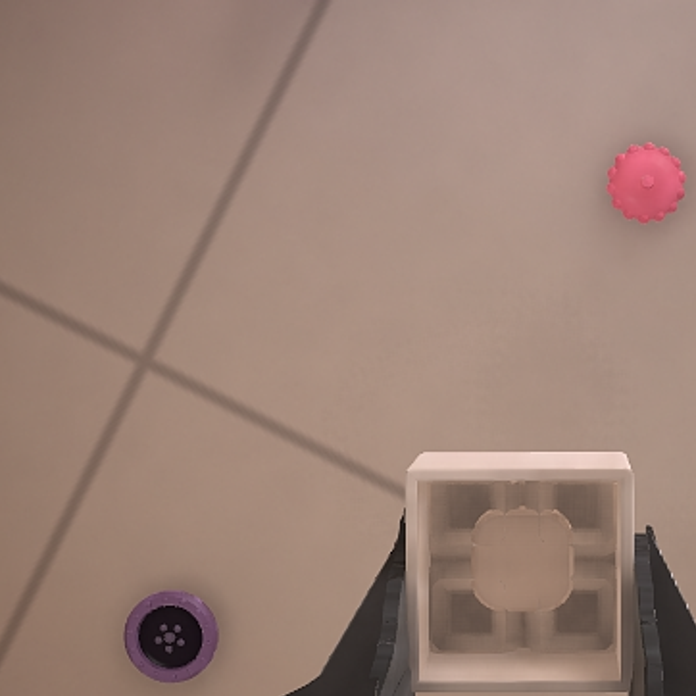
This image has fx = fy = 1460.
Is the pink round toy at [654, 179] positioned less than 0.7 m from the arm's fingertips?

yes

